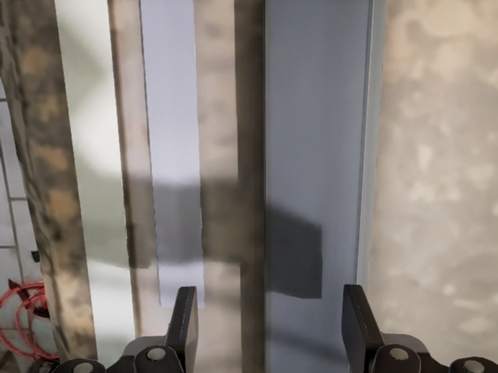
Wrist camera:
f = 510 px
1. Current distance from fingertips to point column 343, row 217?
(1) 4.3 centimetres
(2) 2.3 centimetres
(1)
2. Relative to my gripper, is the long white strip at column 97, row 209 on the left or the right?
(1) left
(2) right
(1)
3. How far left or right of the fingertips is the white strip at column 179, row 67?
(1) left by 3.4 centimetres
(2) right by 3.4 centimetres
(1)
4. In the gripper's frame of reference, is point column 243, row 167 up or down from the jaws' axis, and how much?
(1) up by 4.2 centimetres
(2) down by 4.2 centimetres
(1)
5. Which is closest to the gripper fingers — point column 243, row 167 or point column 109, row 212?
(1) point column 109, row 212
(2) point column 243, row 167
(2)
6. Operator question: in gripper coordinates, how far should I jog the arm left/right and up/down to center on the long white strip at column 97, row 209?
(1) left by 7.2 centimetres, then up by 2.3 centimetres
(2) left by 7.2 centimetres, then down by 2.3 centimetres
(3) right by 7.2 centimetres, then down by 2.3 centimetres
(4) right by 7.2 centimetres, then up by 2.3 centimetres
(1)
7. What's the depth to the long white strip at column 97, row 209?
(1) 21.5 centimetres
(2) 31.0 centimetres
(1)
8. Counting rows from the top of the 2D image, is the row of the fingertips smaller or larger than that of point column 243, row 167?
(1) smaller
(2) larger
(2)
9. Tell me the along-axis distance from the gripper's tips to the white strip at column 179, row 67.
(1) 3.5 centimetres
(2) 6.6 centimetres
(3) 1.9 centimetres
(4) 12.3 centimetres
(1)
